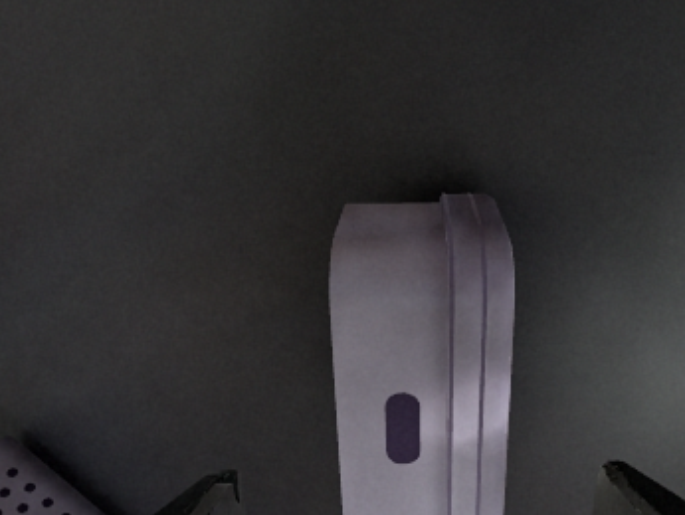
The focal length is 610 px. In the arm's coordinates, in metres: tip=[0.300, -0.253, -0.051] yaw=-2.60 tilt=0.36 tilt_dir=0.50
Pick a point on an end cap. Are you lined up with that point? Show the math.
End cap: at (392, 309)
Going straight down, the gripper lands at: (455, 418)
Gap right in the picture ≈ -0.010 m
Gap up in the picture ≈ 0.021 m
Picture right, in the arm's axes = (cos(yaw), sin(yaw)) = (cos(-2.60), sin(-2.60)) = (-0.857, -0.516)
Picture up, in the arm's axes = (-sin(yaw), cos(yaw)) = (0.516, -0.857)
Move = gap right * picture right + gap up * picture up = -0.010 * (-0.857, -0.516) + 0.021 * (0.516, -0.857) = (0.019, -0.013) m
Target = tip + move = (0.300, -0.253) + (0.019, -0.013) = (0.319, -0.266) m
Distance to move = sqrt(0.019^2 + (-0.013)^2) = 0.023 m
Lined up (within 0.02 m)? 0.023 >= 0.02, so no
